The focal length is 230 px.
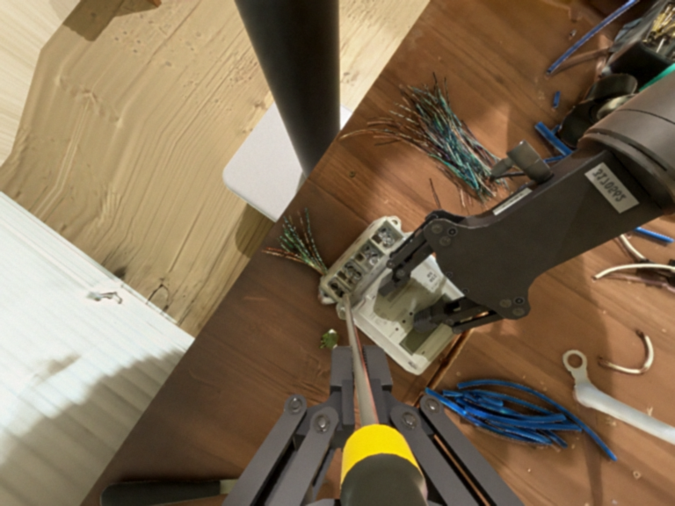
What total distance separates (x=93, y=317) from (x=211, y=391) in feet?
3.34

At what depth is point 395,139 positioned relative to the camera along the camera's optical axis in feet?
0.83

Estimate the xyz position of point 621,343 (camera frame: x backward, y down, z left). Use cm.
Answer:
(-23.9, 9.5, -30.0)

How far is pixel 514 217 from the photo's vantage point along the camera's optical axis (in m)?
0.13

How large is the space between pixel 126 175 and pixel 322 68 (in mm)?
1317

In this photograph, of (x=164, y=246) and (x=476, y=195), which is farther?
(x=164, y=246)

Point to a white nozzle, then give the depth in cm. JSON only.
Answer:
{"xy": [582, 388], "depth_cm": 23.3}

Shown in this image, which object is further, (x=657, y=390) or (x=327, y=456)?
(x=657, y=390)

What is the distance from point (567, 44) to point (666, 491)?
1.592 feet

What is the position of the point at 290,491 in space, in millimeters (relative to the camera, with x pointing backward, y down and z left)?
(-56, 59, 12)

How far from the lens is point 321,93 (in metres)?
0.37

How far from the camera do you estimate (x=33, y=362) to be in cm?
62.4

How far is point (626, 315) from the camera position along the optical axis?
241 mm

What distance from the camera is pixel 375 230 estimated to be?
8.18 inches

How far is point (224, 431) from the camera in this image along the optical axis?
0.816ft

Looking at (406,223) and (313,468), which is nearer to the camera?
(313,468)

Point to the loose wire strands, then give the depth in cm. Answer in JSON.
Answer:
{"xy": [315, 266], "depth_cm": 23.4}

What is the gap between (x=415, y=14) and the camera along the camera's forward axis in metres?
1.09

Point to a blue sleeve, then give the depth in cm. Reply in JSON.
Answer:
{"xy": [505, 397], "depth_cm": 23.9}

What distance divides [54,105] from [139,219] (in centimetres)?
71.1
